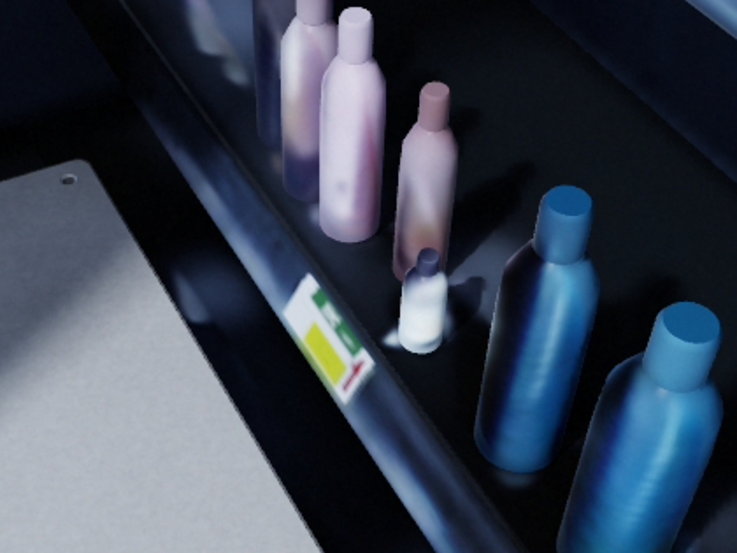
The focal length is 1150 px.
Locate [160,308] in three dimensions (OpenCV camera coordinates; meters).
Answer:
(-0.138, 0.021, 0.765)

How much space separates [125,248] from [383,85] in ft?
0.731

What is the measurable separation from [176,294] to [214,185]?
281 mm

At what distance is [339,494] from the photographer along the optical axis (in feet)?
3.161

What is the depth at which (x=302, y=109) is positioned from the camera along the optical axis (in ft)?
2.494

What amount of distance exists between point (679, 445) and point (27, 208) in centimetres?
51.4

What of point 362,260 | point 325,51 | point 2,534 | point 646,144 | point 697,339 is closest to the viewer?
point 697,339

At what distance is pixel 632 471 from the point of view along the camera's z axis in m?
0.529

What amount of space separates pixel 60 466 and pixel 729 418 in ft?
1.319

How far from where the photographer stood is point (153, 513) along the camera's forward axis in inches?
25.72

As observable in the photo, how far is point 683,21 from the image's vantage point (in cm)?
84.9

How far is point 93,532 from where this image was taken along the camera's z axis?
64.3 cm

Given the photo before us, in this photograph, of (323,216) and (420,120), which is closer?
(420,120)

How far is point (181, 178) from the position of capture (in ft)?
4.062

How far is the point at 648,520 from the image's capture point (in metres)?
0.552

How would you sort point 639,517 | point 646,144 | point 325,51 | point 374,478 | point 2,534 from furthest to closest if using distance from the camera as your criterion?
point 374,478 > point 646,144 > point 325,51 > point 2,534 > point 639,517

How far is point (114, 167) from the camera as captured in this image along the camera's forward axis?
49.06 inches

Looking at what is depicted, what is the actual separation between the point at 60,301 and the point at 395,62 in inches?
13.69

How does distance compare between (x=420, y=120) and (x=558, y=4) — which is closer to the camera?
(x=420, y=120)

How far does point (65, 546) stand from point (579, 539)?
11.07 inches

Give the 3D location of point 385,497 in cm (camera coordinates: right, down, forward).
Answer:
(1.4, 18.6, 96.3)

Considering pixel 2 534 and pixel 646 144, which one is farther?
pixel 646 144

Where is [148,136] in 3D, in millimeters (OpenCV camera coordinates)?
(-246, -156, 1286)
